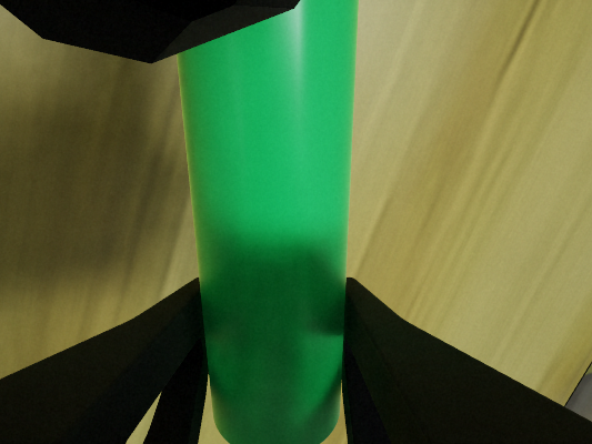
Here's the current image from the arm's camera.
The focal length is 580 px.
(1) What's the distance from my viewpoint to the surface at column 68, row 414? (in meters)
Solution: 0.061
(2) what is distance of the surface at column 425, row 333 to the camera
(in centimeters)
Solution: 8.8
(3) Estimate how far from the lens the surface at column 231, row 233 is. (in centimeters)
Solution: 9.7
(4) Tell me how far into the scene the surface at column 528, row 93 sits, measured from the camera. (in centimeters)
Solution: 24.3
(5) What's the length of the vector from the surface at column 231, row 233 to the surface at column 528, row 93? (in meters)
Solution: 0.190
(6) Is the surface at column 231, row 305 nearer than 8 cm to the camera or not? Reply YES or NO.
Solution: NO
